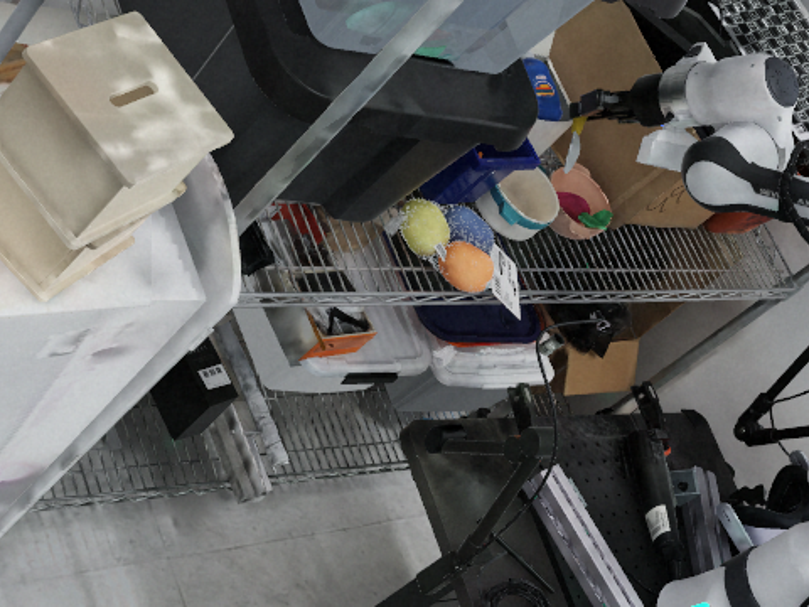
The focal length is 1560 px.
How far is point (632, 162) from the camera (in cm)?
247.0
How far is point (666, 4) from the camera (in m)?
1.803
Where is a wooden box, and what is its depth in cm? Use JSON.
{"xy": [144, 118], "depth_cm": 150.2}
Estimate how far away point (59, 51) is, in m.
1.476
